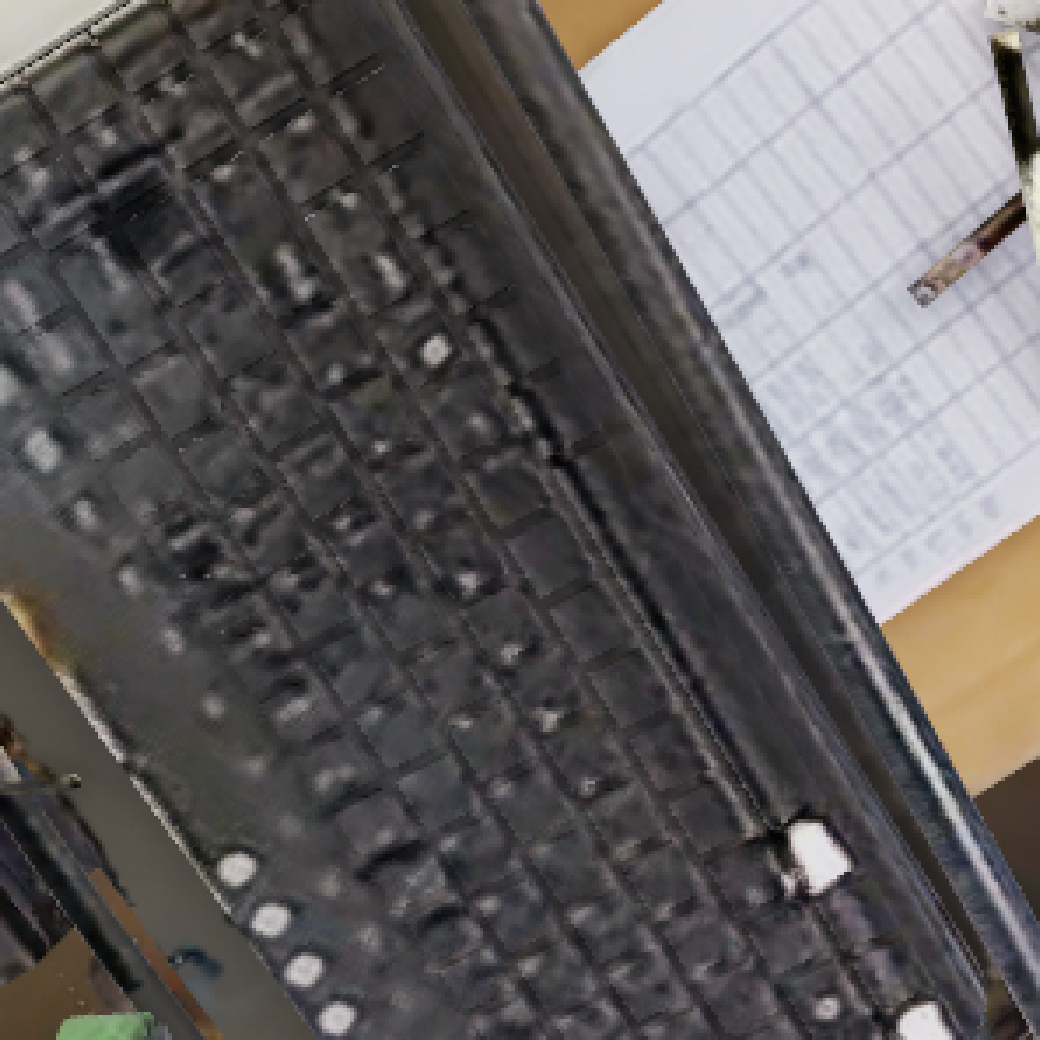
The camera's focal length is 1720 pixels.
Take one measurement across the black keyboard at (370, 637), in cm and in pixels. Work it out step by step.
True span ~ 16.0 cm
Endpoints: (136, 785), (670, 448)
Apparent span = sqrt((670 - 136)**2 + (785 - 448)**2) = 631 px
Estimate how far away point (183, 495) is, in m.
0.41
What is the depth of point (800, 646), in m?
0.43
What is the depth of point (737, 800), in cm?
42.4
